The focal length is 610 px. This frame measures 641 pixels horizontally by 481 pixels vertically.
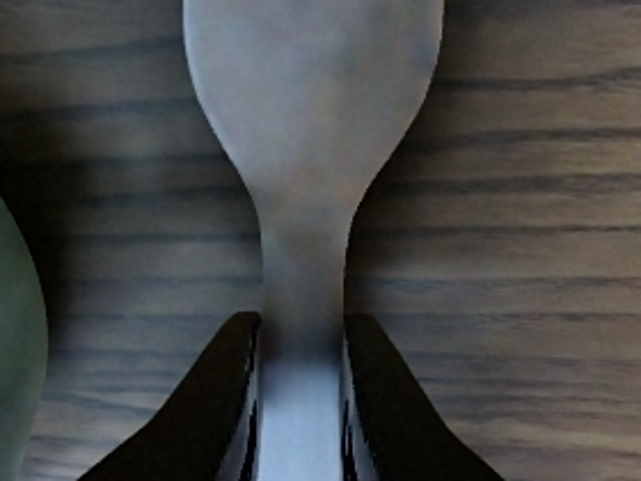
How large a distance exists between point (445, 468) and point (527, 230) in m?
0.063

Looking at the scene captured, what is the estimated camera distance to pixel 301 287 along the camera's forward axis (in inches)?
3.44

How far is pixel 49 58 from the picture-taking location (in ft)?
0.320

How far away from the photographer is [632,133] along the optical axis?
0.102 m

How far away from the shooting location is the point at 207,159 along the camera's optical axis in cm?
10.5

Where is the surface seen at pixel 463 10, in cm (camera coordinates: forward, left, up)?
(9.4, -2.2, 3.6)

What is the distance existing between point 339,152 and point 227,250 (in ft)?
0.127

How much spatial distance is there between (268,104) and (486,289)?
0.057m

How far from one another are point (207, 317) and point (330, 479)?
3.7 centimetres

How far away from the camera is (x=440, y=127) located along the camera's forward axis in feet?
0.334

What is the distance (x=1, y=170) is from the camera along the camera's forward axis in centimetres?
10.6

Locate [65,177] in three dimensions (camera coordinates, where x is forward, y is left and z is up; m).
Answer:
(0.106, 0.046, 0.012)

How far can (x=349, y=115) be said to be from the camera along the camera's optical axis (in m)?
0.082

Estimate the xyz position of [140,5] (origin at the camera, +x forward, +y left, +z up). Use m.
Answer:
(0.094, 0.029, 0.038)

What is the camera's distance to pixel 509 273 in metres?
0.113

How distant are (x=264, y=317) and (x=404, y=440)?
3.6 cm

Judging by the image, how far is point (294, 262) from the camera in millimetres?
85
